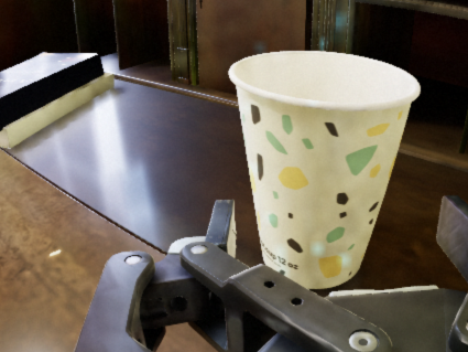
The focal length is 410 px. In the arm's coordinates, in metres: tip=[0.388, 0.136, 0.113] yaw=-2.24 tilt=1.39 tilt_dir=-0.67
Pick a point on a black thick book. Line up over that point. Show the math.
Black thick book: pixel (0, 106)
Spot straight below the gripper: (321, 307)
Gap right in the picture ≈ -0.294 m
Gap up in the picture ≈ 0.192 m
Picture right, in the arm's axes = (cos(yaw), sin(yaw)) = (cos(-2.24), sin(-2.24)) = (-0.620, -0.784)
Picture up, in the arm's axes = (-sin(yaw), cos(yaw)) = (0.784, -0.620)
Move = gap right × picture right + gap up × picture up = -0.294 × (-0.620, -0.784) + 0.192 × (0.784, -0.620) = (0.333, 0.111) m
New position = tip + move = (0.388, 0.136) + (0.333, 0.111) = (0.721, 0.247) m
Distance to move = √(0.333² + 0.111²) = 0.351 m
Lined up to begin with (within 0.02 m)? 0.351 ≥ 0.02, so no
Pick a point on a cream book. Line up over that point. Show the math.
Cream book: pixel (107, 82)
Spot straight below the gripper: (321, 307)
Gap right in the picture ≈ -0.238 m
Gap up in the picture ≈ 0.359 m
Picture right, in the arm's axes = (cos(yaw), sin(yaw)) = (cos(-2.24), sin(-2.24)) = (-0.620, -0.784)
Picture up, in the arm's axes = (-sin(yaw), cos(yaw)) = (0.784, -0.620)
Move = gap right × picture right + gap up × picture up = -0.238 × (-0.620, -0.784) + 0.359 × (0.784, -0.620) = (0.429, -0.036) m
New position = tip + move = (0.388, 0.136) + (0.429, -0.036) = (0.817, 0.100) m
Distance to move = √(0.429² + (-0.036)²) = 0.431 m
Lined up to begin with (within 0.02 m)? 0.431 ≥ 0.02, so no
